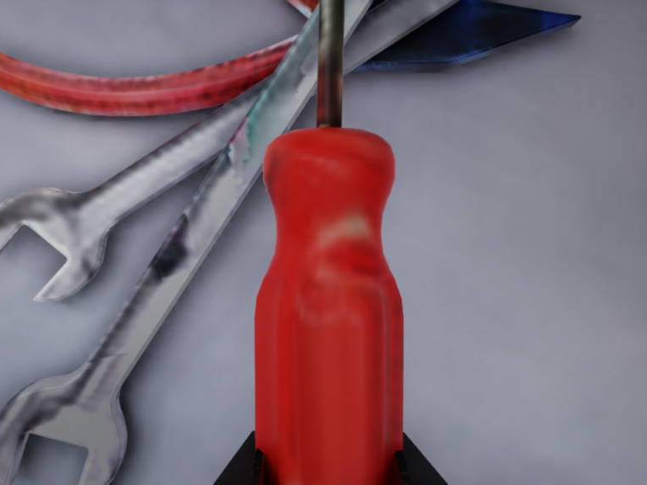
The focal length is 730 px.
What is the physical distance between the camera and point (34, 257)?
6.82 inches

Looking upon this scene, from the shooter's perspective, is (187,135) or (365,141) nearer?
(365,141)

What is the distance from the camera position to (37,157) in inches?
6.88

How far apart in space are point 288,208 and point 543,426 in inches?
4.21

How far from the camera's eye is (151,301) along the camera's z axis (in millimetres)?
159

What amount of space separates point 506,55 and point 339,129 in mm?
98

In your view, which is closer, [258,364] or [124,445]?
[258,364]

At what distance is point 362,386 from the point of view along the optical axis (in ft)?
0.309

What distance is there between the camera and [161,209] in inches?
6.87

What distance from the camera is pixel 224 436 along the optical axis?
17.2cm

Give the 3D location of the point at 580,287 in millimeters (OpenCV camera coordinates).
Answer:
(61, 11, 176)

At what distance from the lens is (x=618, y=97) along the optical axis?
179 mm

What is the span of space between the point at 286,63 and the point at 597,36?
8.0 centimetres

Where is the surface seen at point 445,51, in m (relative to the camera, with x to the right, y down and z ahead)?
(0.028, -0.044, 0.171)

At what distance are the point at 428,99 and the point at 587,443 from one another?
0.295ft

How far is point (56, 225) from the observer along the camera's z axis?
0.161 meters

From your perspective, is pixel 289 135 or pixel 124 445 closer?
pixel 289 135
